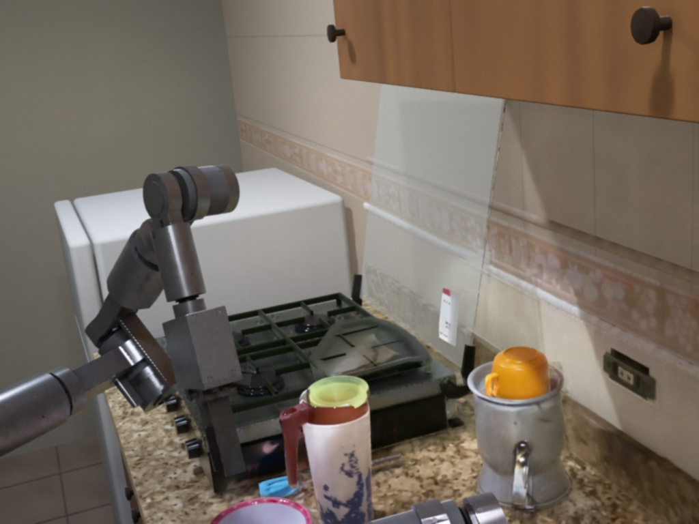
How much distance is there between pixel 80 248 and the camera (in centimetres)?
206.1

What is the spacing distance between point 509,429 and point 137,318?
0.539 metres

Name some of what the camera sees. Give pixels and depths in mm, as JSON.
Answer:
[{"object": "translucent yellow-green lid", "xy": [321, 393], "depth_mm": 1237}, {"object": "silver juicer", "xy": [534, 428], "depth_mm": 1216}]

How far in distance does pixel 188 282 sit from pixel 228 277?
1216 millimetres

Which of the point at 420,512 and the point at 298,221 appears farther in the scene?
the point at 298,221

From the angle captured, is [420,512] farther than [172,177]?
No

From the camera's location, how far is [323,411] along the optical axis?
1173 mm

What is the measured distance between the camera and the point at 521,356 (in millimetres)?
1231

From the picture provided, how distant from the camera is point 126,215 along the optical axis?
231.0 centimetres

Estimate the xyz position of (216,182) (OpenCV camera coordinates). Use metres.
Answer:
(-0.157, -0.094, 1.042)

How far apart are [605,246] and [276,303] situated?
1.194 m

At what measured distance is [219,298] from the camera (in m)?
2.214

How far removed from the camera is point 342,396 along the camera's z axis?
1239 millimetres

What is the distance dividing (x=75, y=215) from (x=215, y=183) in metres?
1.453

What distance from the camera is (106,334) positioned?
4.033ft

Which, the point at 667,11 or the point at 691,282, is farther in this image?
the point at 691,282

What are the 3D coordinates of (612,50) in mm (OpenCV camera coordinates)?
(210, -169, 702)

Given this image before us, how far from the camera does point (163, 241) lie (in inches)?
39.40
